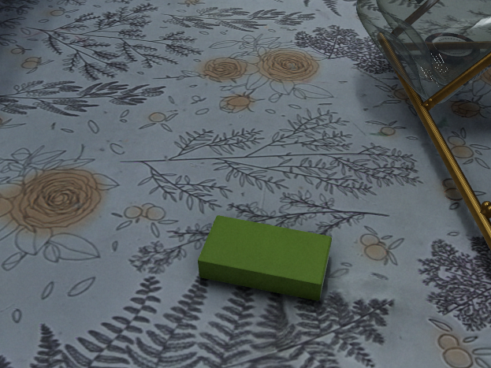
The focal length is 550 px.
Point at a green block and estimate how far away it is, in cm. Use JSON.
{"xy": [298, 276], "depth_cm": 22.6}
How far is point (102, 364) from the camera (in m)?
0.208
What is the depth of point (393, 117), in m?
0.330
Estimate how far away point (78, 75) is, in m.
0.341
